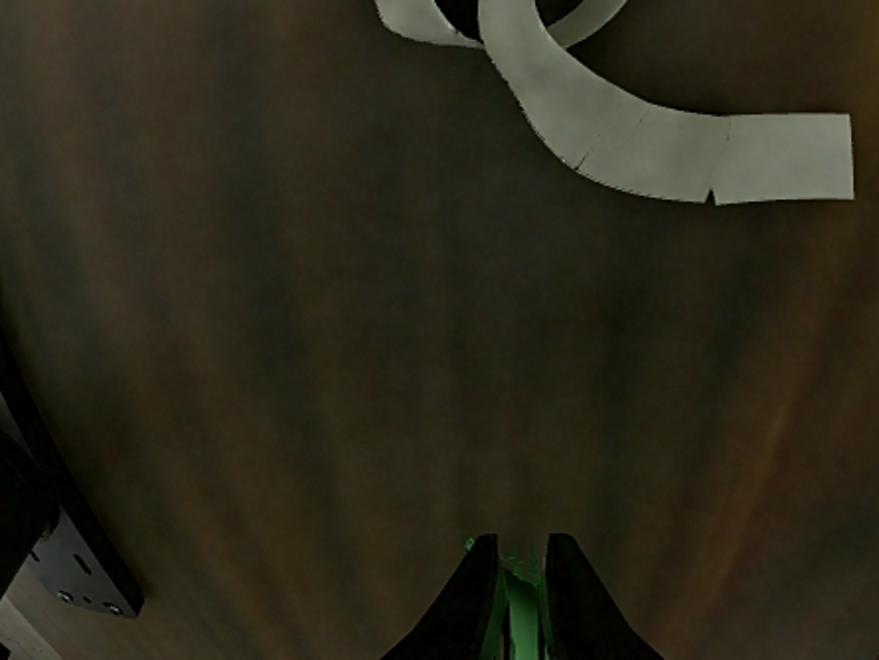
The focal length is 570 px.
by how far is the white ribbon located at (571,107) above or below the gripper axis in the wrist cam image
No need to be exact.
7 centimeters up in the tool frame.
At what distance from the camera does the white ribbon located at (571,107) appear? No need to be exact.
Close to 9 centimeters.
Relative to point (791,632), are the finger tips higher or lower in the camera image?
In the camera image, the finger tips appear higher than point (791,632).
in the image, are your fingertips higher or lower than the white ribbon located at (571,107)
In the image, the fingertips appear lower than the white ribbon located at (571,107).
